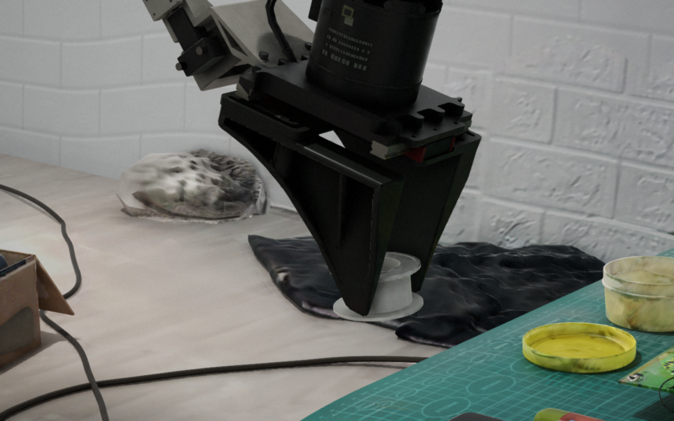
(1) How far off is the green circuit board at <652, 371> from the black cord at <357, 359>, in feet? Number only.
Solution: 2.5
(2) Depth ordering question: the yellow lid at <567, 356> in front of the black cord at <357, 359> relative to the camera? Answer yes or no.
Solution: Yes.
(3) Find the depth of the green circuit board at <652, 371>. In feet, please. Number only.
Solution: 2.8
